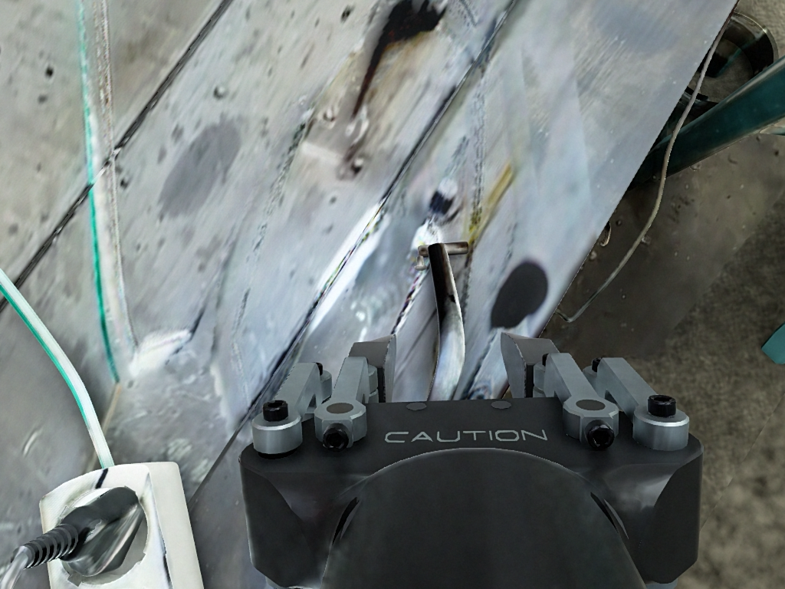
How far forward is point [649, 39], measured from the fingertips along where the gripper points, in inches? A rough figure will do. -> Point [649, 39] is 4 in ahead.
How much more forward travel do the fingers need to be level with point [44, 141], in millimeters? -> 88 mm from the fingertips.
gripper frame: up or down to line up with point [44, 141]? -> The gripper should go up.
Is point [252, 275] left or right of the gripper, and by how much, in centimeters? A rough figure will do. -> I'd say 9 cm to the left.
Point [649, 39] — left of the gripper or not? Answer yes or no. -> no
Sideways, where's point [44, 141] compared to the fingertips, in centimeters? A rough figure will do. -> Around 21 cm to the left.
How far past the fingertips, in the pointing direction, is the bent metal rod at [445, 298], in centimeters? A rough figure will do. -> 3 cm from the fingertips.
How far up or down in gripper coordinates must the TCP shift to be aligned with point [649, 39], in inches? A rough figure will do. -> It's 5 in up.
